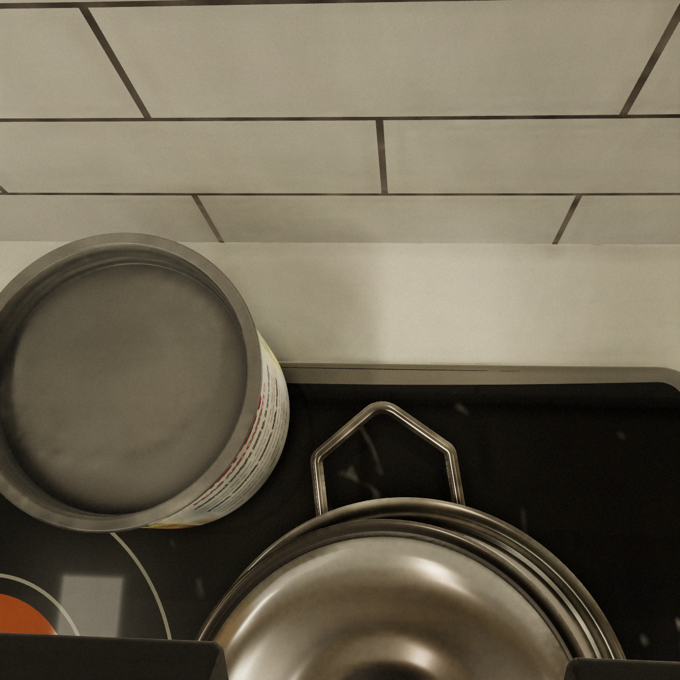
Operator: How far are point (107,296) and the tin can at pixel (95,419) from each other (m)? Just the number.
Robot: 0.029
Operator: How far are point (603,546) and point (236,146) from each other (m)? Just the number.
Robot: 0.138
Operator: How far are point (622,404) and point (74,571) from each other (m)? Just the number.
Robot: 0.156
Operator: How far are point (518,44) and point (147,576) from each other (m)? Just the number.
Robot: 0.160
